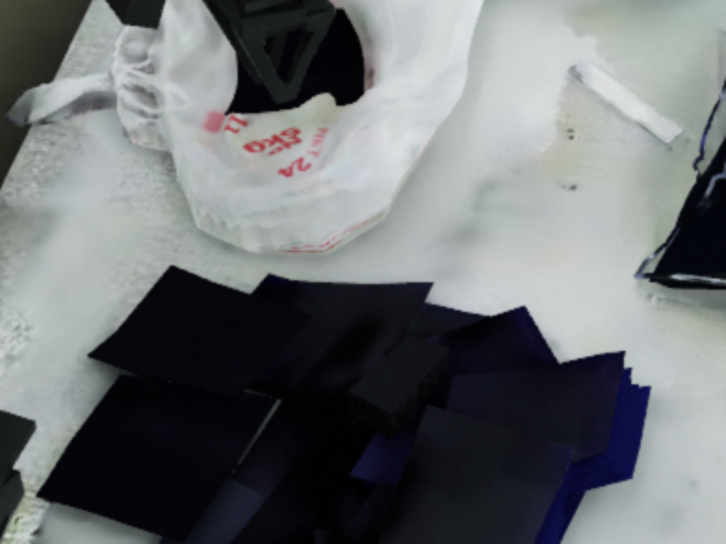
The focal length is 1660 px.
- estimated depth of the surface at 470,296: 1.211 meters
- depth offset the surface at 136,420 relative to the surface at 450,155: -0.192 meters
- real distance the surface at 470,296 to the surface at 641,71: 0.288 meters
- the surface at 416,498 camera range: 1.021 meters
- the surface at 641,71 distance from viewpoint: 1.376 meters
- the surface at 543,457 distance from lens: 1.042 meters
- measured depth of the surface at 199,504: 1.067 meters
